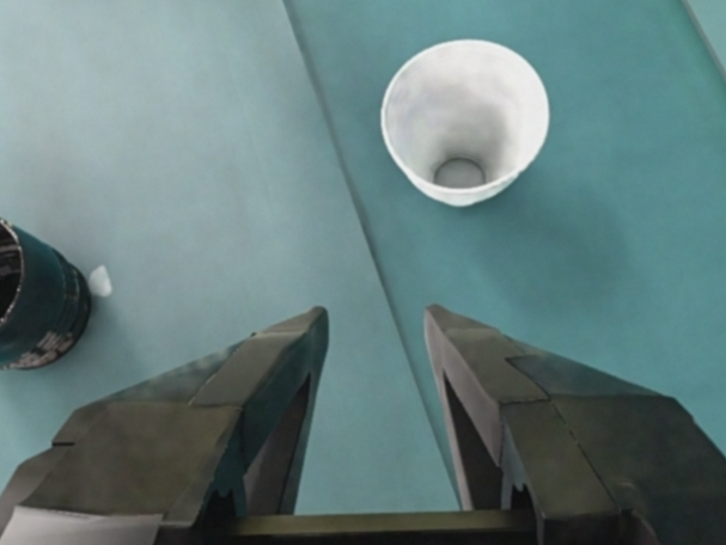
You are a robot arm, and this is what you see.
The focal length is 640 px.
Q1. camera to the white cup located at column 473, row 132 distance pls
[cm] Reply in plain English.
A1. Somewhere near 35.5 cm.

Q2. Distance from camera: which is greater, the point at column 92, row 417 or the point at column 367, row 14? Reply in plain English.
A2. That would be the point at column 367, row 14.

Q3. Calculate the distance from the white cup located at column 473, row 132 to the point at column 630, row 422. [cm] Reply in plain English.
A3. About 28.7 cm.

